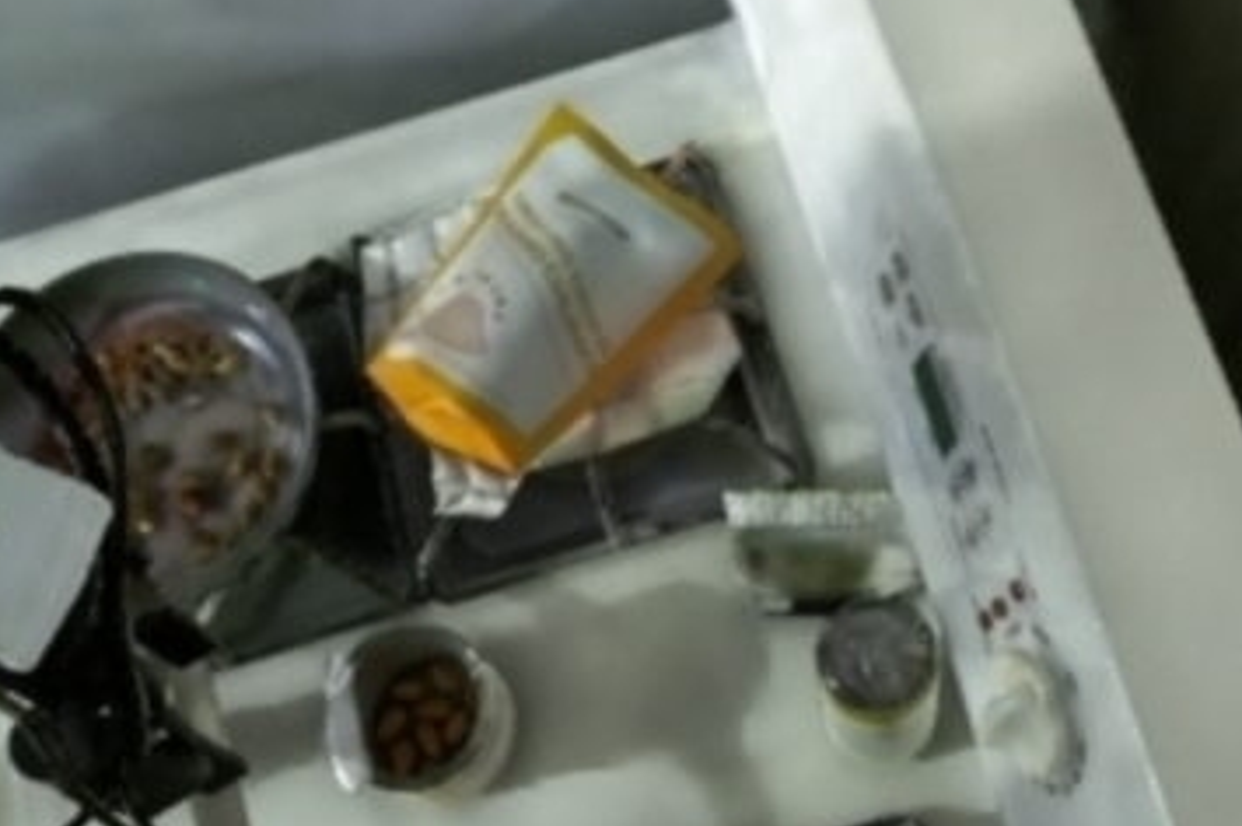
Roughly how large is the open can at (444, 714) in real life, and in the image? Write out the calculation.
Real size ≈ 9.6 cm
Edges: (326, 714), (514, 714)
Size in pixels = 514 − 326 = 188 px
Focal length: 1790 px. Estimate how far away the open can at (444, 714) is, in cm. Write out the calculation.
Depth = focal length × real size ÷ size in pixels = 1790 × 9.6 ÷ 188 = 91.4 cm
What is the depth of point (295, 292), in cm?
100.4
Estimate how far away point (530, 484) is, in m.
1.008
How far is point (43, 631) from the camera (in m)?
0.573
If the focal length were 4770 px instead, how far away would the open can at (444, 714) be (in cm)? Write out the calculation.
Depth = focal length × real size ÷ size in pixels = 4770 × 9.6 ÷ 188 = 243.6 cm
